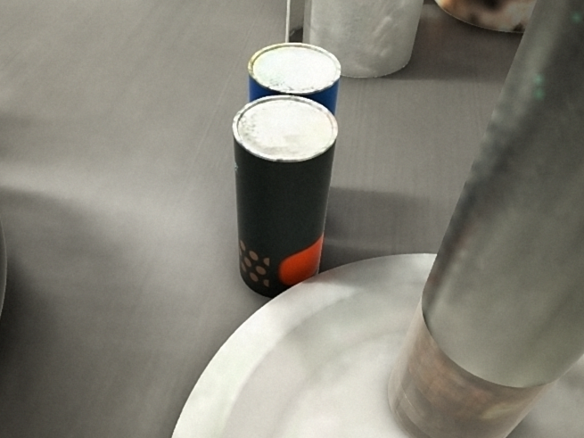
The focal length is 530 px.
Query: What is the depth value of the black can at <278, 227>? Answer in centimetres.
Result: around 21.9 centimeters
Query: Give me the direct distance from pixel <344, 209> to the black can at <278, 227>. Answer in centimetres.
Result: around 9.0 centimeters
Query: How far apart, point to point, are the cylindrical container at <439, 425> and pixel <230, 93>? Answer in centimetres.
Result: around 26.1 centimeters
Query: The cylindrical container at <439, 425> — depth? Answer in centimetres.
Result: around 19.2 centimeters
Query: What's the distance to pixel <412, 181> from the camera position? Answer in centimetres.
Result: around 31.9 centimeters
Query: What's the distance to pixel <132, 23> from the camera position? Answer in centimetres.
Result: around 43.5 centimeters
